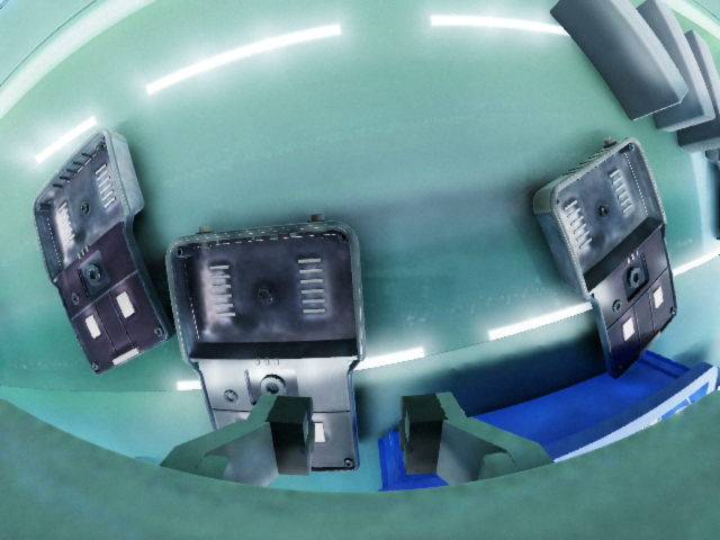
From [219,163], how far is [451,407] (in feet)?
0.543

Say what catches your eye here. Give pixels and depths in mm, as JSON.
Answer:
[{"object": "grey casing", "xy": [302, 341], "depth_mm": 160}]

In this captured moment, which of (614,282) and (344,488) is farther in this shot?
(344,488)

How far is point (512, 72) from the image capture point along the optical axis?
0.154 m

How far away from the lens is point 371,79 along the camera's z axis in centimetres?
15.5

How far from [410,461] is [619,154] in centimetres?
22.1

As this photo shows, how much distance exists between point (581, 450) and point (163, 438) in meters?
0.262

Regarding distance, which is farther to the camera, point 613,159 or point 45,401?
point 45,401

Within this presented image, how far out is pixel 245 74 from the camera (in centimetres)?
15.4

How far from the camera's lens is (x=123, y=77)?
15.1 centimetres

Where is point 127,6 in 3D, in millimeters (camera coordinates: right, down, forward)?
(-200, -227, 145)

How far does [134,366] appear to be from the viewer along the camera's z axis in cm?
17.1

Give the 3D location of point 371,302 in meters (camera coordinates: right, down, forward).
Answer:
(0.006, 0.017, 0.167)

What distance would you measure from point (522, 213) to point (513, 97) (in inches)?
2.90

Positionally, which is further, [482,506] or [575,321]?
[575,321]

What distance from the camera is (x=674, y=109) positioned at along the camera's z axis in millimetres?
128

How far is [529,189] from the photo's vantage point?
0.530ft

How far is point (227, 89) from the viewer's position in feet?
0.507
